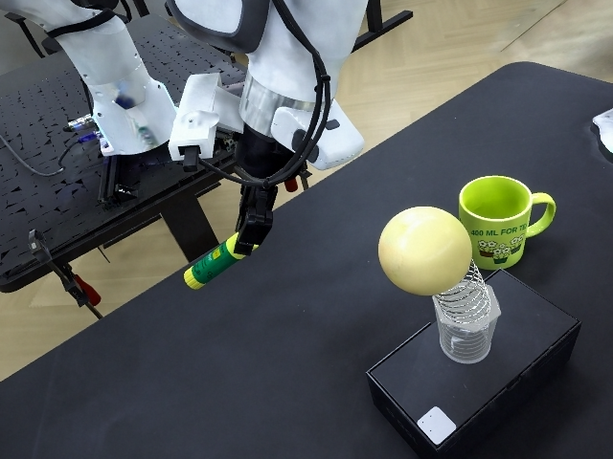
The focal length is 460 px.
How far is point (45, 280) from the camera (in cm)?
194.8
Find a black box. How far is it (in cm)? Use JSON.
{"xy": [440, 402], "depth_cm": 43.5}
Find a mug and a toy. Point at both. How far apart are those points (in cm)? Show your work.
Mug: pixel (495, 234), depth ≈ 56.8 cm
Toy: pixel (413, 237), depth ≈ 34.7 cm
Difference in the image plane ≈ 15.3 cm
Depth difference = 56.8 - 34.7 = 22.1 cm
Straight-line distance = sqrt(difference in the image plane^2 + depth difference^2) = sqrt(15.3^2 + 22.1^2) = 26.9 cm
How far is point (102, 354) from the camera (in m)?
0.660
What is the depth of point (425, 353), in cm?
47.2
